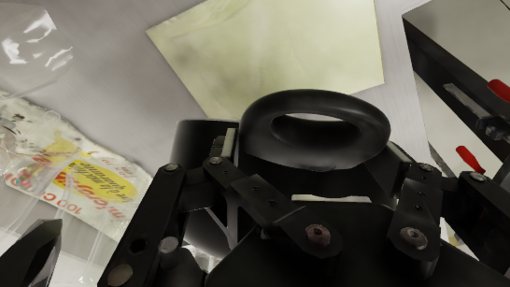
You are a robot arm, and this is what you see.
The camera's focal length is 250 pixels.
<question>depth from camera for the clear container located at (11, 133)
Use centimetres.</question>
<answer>about 36.7 cm</answer>
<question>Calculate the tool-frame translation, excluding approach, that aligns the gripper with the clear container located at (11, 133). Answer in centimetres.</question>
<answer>left: 38.1 cm / down: 8.6 cm</answer>
